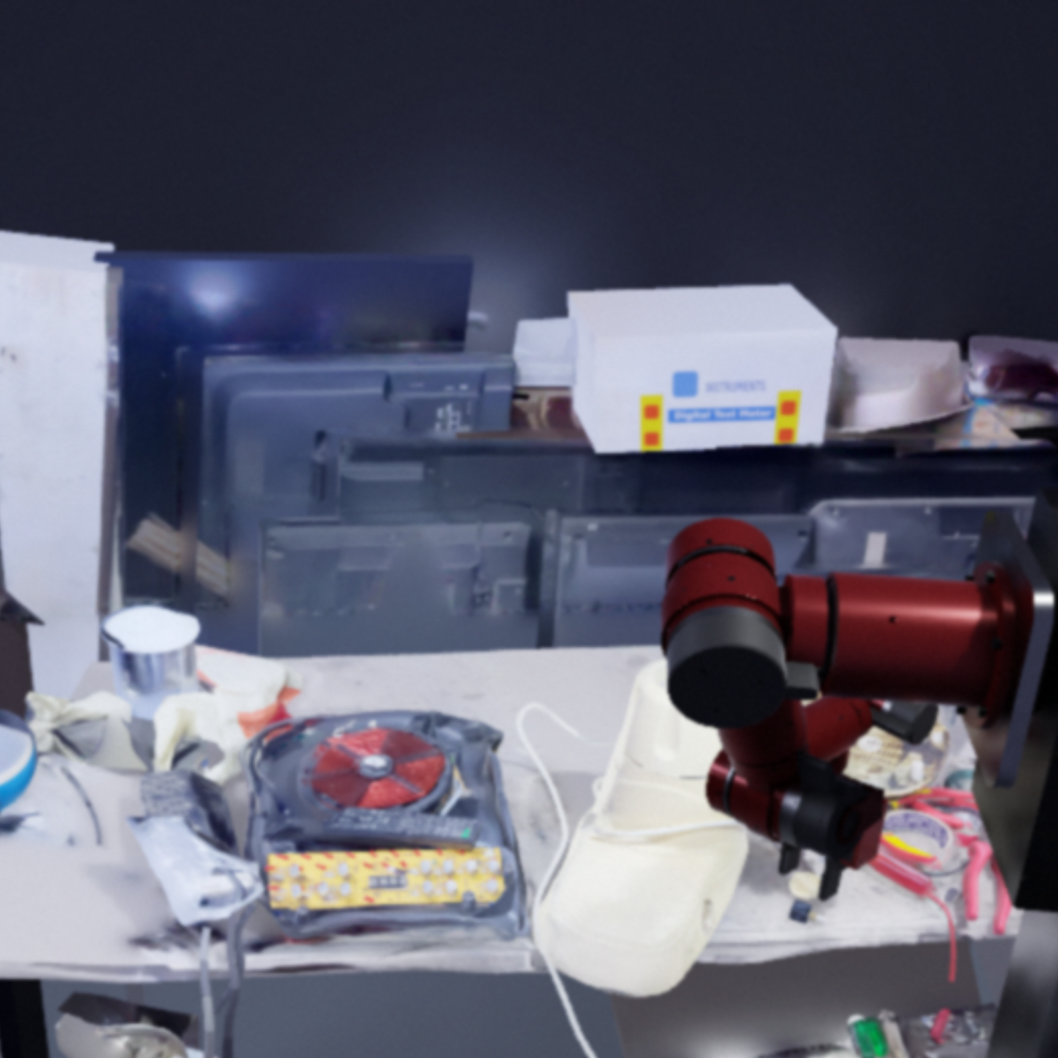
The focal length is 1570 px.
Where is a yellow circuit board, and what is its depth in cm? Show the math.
Location: (454, 868)
Opposite edges: (269, 881), (501, 873)
Size in the image = √((501 − 269)² + (881 − 873)²) = 232 px
Physical size ≈ 27.5 cm
Distance from the camera = focal length × physical size / size in the image = 1570 × 27.5 / 232 = 186.1 cm
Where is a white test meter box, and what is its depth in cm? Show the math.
Location: (684, 357)
Opposite edges: (576, 372), (833, 364)
Size in the image = √((833 − 576)² + (372 − 364)²) = 257 px
Physical size ≈ 53.3 cm
Distance from the camera = focal length × physical size / size in the image = 1570 × 53.3 / 257 = 325.6 cm
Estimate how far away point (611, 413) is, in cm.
321.8
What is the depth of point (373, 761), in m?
2.04
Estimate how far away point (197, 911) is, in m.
1.80
